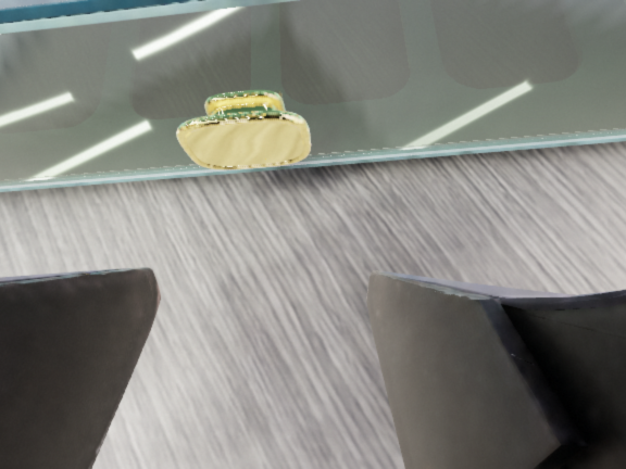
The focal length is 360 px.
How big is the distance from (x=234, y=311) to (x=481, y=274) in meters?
0.096

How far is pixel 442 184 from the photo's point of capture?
153 mm

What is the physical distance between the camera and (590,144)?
155 mm

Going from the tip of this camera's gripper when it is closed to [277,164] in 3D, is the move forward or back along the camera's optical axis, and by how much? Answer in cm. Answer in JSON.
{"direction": "forward", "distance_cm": 2.2}

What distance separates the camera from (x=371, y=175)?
0.156 metres

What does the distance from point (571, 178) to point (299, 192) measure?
11.0cm

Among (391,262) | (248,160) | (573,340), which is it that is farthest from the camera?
(391,262)

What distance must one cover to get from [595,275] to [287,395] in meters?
0.122

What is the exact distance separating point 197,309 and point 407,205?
95 millimetres

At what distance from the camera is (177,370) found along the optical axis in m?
0.136

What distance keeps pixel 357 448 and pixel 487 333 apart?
0.105m

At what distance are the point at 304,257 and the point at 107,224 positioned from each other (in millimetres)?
88

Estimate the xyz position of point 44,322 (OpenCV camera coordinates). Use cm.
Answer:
(-4.4, 1.4, 5.7)

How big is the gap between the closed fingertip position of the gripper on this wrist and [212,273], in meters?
0.055

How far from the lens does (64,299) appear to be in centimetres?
6.2

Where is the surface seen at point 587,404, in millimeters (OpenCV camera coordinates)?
(23, 14, 31)

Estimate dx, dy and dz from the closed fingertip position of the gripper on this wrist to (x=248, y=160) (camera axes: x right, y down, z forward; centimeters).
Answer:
(-0.7, -3.3, 1.9)

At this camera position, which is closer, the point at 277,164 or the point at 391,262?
the point at 277,164

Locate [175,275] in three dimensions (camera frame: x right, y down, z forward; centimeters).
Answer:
(-5.7, 1.7, 14.7)

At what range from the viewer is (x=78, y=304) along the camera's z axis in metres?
0.066

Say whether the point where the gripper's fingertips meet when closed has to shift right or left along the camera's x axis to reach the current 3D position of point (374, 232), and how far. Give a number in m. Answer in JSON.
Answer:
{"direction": "right", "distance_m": 0.039}

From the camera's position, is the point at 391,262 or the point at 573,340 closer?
the point at 573,340

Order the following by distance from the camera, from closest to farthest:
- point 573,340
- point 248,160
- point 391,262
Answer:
point 573,340, point 248,160, point 391,262

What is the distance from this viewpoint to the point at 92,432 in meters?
0.072

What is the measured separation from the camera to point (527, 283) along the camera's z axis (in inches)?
5.50

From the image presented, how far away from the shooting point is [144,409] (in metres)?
0.132

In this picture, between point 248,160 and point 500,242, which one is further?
point 500,242
